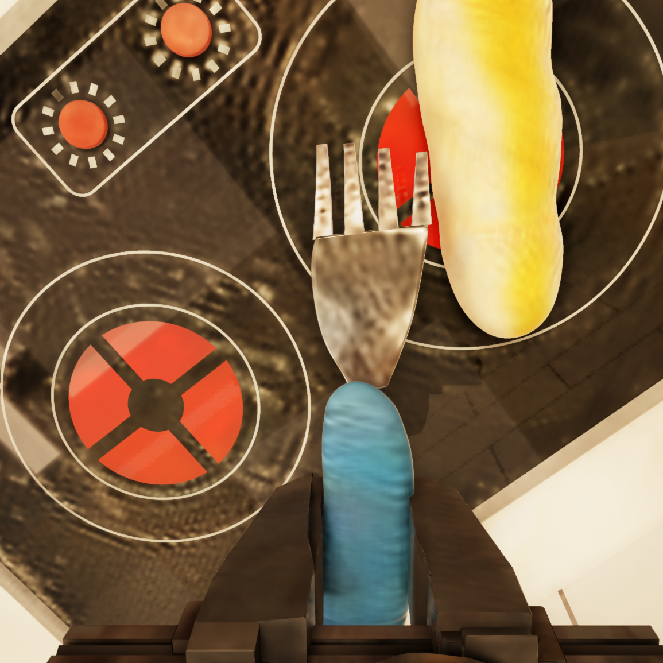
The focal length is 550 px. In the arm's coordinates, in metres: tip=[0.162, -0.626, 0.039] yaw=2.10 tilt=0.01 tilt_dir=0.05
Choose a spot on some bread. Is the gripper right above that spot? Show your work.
Bread: at (490, 26)
Where the gripper would land: (366, 454)
Gap right in the image ≈ 0.027 m
Gap up in the image ≈ 0.113 m
Image right, in the arm's axes = (cos(yaw), sin(yaw)) = (cos(2.10), sin(2.10)) = (-0.505, 0.863)
Image up, in the arm's axes = (-sin(yaw), cos(yaw)) = (-0.863, -0.505)
Move = gap right × image right + gap up × image up = 0.027 × (-0.505, 0.863) + 0.113 × (-0.863, -0.505) = (-0.111, -0.034) m
New position = tip + move = (0.162, -0.626) + (-0.111, -0.034) = (0.051, -0.660) m
Length of the move = √((-0.111)² + (-0.034)²) = 0.116 m
Lined up (within 0.02 m)? 0.116 ≥ 0.02, so no
